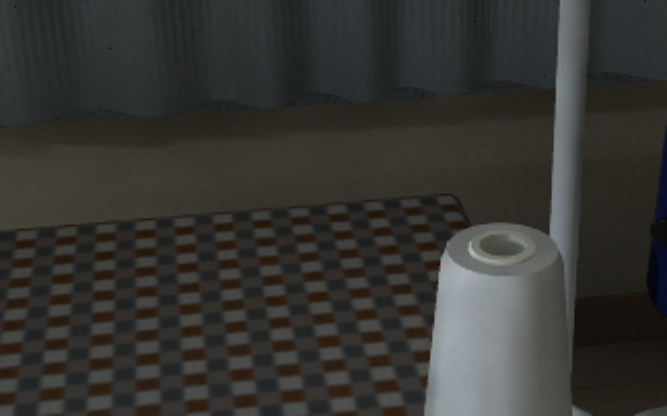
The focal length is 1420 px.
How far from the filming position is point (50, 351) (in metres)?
0.957

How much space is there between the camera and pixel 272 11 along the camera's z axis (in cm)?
191.9

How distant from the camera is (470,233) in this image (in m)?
0.512

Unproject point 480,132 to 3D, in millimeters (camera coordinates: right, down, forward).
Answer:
(224, -114, 2143)

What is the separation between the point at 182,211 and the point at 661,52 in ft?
2.447

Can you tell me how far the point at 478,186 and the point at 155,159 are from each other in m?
0.494

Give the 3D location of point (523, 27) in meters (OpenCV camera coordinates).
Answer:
(0.271, -0.257, 2.004)

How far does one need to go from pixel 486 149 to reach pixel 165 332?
49.04 inches

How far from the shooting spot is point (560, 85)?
21.41 inches

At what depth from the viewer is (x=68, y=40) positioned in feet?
6.391

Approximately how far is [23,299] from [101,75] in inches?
39.15

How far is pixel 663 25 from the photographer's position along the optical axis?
2.003m

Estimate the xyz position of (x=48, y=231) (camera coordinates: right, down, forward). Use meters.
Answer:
(-0.220, 0.018, 1.112)

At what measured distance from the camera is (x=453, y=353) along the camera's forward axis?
0.501 metres

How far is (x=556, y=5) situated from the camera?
1963 millimetres

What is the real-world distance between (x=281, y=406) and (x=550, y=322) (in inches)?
16.47

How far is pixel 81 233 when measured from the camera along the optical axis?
1108mm
